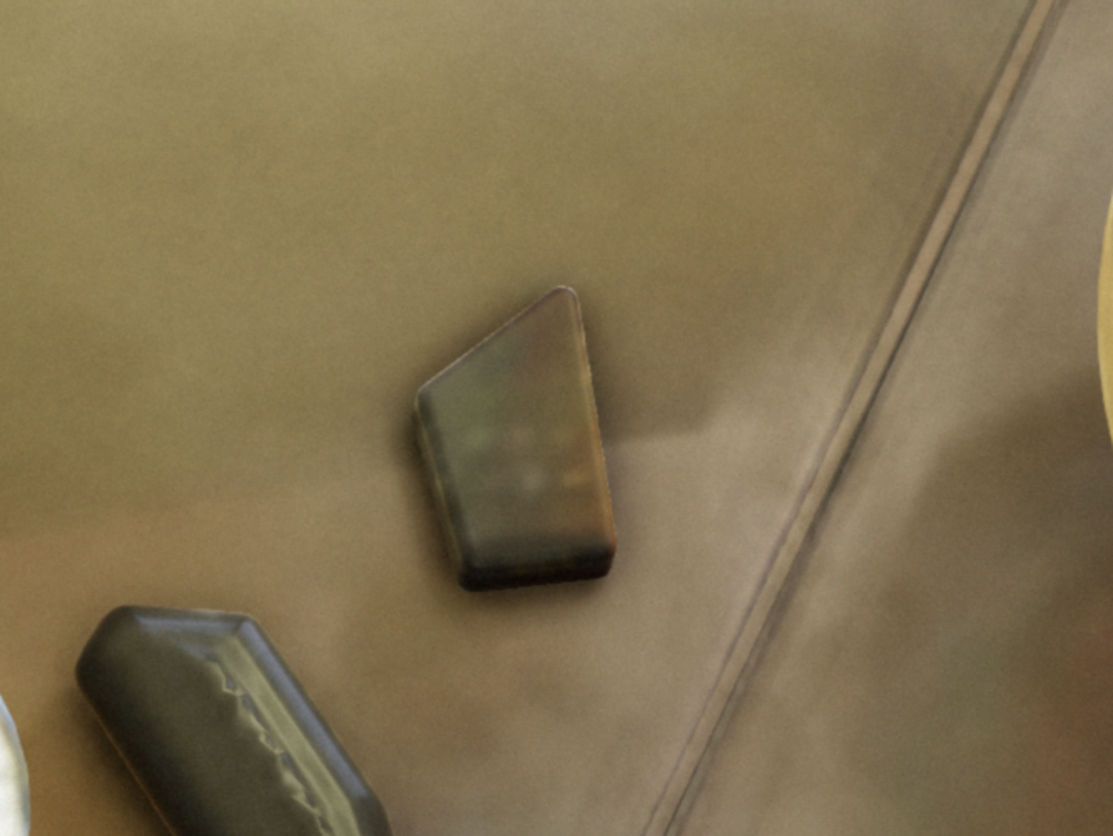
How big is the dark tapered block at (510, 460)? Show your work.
Physical size ≈ 7.8 cm
Opposite edges: (491, 335), (531, 586)
Size in the image = √((531 − 491)² + (586 − 335)²) = 254 px
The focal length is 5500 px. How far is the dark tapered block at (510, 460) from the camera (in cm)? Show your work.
Depth = focal length × physical size / size in the image = 5500 × 7.8 / 254 = 168.9 cm
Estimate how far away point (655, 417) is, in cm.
163.4
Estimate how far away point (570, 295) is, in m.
1.631
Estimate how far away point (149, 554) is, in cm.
158.8
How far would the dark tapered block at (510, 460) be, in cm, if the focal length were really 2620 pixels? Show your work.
Depth = focal length × physical size / size in the image = 2620 × 7.8 / 254 = 80.5 cm
